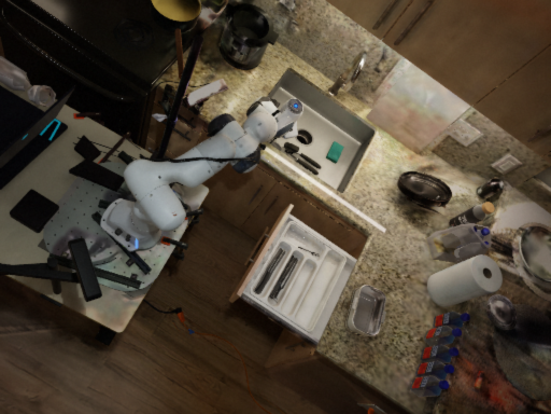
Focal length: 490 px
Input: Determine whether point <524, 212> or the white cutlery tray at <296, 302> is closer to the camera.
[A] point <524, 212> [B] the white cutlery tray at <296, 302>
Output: B
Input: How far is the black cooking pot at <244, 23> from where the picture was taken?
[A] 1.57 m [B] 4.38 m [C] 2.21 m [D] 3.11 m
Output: C
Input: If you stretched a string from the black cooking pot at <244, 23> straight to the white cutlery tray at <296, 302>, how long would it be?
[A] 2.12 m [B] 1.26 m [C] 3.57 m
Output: B
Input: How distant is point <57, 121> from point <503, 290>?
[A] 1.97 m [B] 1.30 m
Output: A
